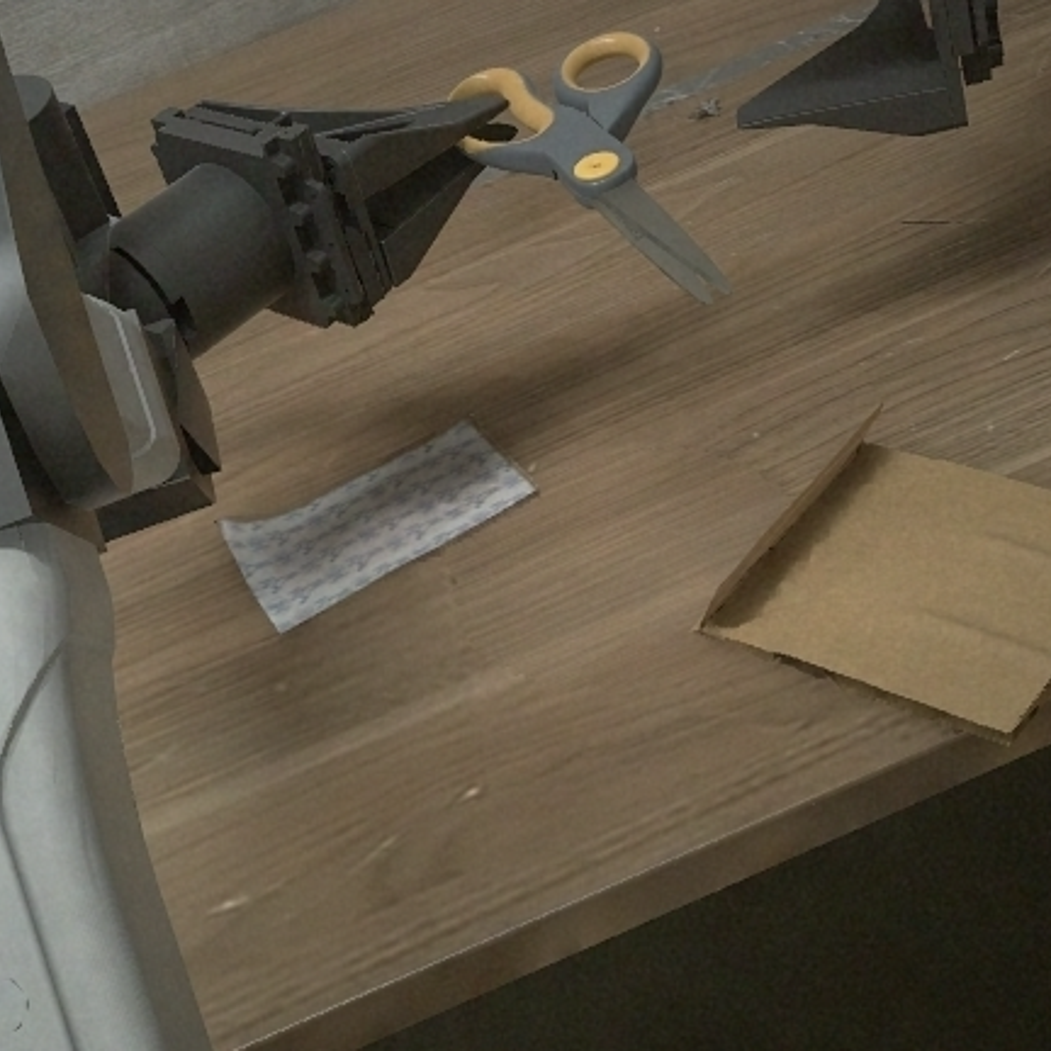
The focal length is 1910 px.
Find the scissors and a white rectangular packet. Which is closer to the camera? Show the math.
Scissors: pixel (589, 125), depth ≈ 68.9 cm
White rectangular packet: pixel (351, 524), depth ≈ 80.3 cm
Compare the depths: 68.9 < 80.3
Closer: scissors
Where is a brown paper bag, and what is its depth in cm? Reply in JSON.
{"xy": [937, 589], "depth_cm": 67.7}
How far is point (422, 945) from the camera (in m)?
0.631
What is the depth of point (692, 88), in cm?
100.9
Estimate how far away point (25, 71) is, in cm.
117.0
